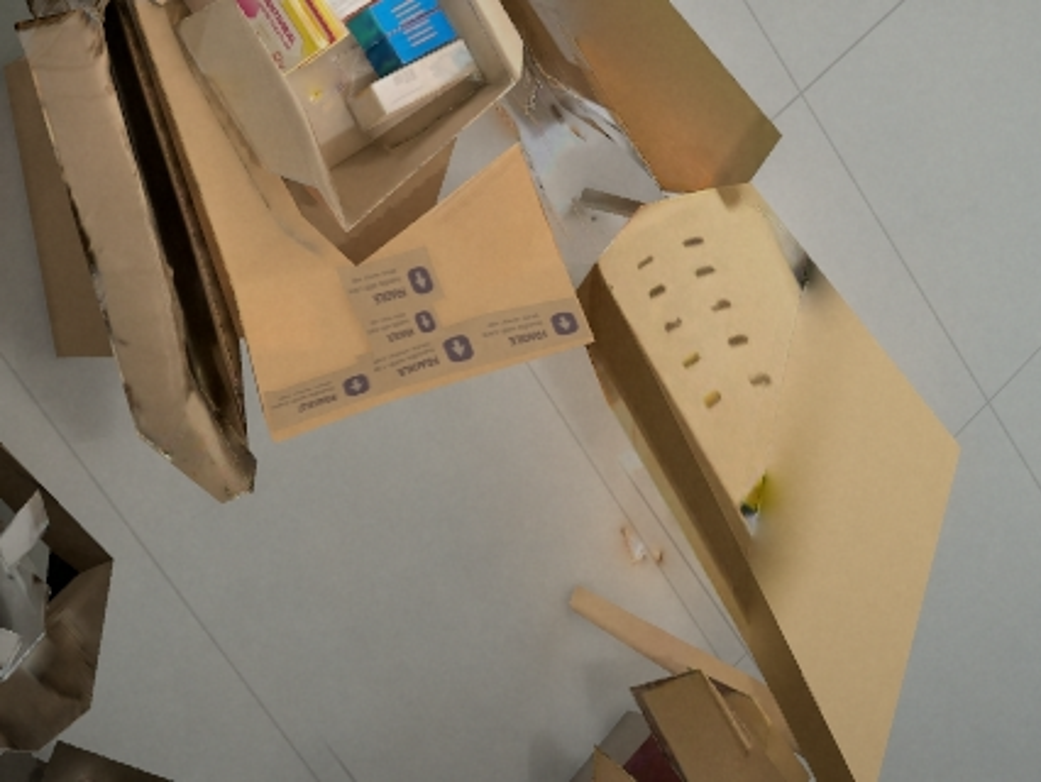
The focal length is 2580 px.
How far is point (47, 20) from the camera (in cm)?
281.1
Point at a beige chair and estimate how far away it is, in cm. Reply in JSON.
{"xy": [834, 555], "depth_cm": 338.2}
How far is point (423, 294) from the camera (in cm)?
293.4
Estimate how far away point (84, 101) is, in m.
2.821
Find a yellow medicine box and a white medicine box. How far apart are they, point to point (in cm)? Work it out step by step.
Yellow medicine box: at (328, 15), depth ~ 286.9 cm
White medicine box: at (382, 103), depth ~ 289.5 cm
Gap across the image ~ 11.1 cm
Depth gap = 289.5 - 286.9 = 2.6 cm
Straight-line distance = sqrt(gap across the image**2 + depth gap**2) = sqrt(11.1**2 + 2.6**2) = 11.4 cm
